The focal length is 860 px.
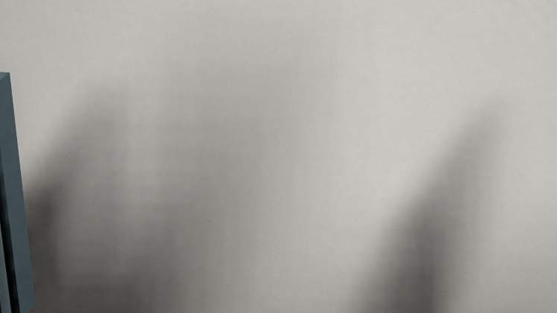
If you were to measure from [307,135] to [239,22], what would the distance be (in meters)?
0.022

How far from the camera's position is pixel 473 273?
144mm

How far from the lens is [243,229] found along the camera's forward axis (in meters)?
0.146

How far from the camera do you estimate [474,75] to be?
0.468ft

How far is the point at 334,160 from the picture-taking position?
14.5 cm

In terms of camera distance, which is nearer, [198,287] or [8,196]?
[8,196]

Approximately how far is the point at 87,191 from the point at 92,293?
17 mm

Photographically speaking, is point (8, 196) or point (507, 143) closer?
point (8, 196)

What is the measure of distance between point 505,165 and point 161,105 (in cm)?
5.9

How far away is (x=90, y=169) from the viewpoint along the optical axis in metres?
0.148

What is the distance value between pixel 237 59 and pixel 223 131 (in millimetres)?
12

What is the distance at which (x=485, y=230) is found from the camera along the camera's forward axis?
0.471ft

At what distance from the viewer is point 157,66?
0.146 m

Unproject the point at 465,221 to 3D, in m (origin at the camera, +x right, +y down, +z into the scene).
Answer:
(0.031, 0.011, 0.144)

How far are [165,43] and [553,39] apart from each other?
0.065 m

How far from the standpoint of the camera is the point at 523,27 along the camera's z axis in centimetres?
14.2

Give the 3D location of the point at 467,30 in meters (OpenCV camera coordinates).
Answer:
(0.031, -0.021, 0.143)

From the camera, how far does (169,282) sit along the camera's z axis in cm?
14.8

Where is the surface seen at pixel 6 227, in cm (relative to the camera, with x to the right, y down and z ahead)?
(-2.5, 0.7, 8.1)

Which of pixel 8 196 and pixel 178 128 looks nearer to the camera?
pixel 8 196
